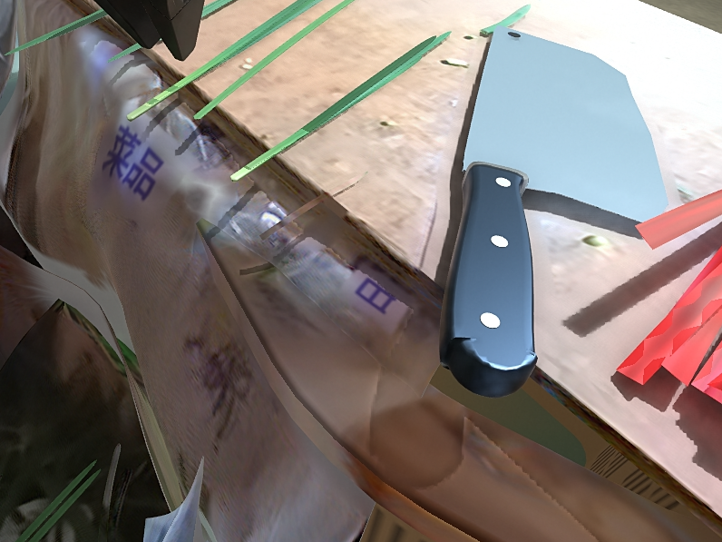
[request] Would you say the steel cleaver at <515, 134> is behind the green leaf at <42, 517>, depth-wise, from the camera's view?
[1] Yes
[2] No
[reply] 2
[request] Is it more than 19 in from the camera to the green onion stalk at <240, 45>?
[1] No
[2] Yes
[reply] 1
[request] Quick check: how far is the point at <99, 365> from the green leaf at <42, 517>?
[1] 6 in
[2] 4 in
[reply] 1
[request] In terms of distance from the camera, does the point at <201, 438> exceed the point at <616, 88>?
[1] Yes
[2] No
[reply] 2
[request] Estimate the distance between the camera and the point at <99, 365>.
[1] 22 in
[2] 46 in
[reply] 1
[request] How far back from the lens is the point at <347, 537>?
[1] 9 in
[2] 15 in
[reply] 1
